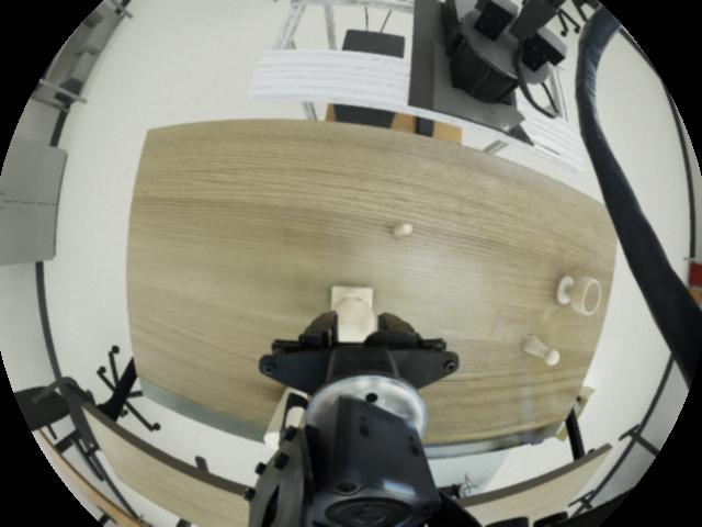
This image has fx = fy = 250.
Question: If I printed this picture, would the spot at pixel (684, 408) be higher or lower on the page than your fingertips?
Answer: lower

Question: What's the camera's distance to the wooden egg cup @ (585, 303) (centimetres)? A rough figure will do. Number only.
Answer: 23

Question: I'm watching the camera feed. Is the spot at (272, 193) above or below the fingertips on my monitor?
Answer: above

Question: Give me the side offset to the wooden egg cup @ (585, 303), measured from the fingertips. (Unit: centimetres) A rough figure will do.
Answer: right: 31

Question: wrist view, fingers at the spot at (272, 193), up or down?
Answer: up

